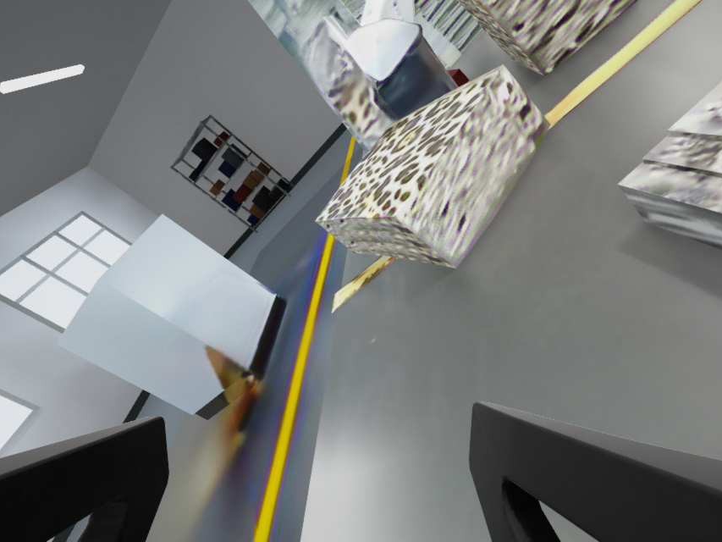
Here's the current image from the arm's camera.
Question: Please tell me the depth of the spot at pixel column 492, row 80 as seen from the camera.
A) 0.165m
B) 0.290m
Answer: B)

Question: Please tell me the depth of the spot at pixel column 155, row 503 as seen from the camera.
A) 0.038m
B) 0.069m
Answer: B)

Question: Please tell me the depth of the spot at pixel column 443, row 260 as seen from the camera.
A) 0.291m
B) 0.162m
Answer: A)

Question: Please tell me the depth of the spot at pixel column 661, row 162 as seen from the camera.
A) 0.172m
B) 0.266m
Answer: A)

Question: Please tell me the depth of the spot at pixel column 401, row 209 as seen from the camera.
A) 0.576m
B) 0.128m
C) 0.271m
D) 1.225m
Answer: C)

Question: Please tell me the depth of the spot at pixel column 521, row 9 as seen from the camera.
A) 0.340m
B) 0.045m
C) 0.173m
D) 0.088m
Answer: A)

